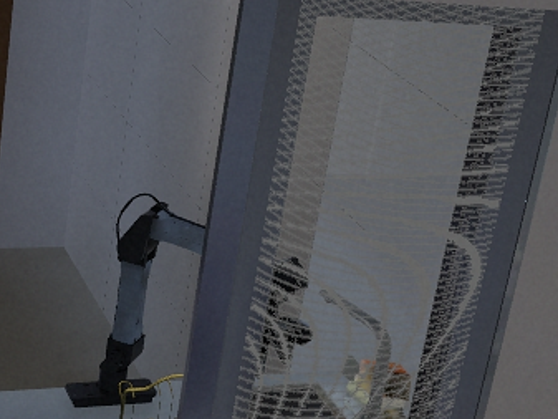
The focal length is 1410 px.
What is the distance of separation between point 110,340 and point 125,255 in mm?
216

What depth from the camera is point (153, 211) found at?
3063 millimetres

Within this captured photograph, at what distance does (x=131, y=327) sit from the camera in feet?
10.17

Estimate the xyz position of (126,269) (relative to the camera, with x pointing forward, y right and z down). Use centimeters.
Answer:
(305.5, -33.0, 12.9)

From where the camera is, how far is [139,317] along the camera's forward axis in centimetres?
310.8

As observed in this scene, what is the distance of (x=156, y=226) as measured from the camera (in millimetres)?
2992

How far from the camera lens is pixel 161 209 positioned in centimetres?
303.3

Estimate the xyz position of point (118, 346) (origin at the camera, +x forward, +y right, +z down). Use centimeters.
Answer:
(311.8, -35.5, 30.4)

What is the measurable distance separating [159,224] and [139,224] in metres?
0.04

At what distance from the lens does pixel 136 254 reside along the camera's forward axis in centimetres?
301.6

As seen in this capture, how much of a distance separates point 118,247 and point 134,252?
3.9 centimetres

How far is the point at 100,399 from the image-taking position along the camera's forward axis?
3.16 metres

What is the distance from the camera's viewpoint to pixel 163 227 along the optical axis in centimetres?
299.2

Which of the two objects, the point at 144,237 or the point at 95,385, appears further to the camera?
the point at 95,385

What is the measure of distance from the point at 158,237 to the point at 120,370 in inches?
13.90

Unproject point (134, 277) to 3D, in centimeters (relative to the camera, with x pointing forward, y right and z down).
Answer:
(305.8, -31.2, 14.7)

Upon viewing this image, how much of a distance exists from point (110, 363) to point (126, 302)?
0.15m

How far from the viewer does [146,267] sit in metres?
3.06

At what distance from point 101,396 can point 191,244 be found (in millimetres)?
438
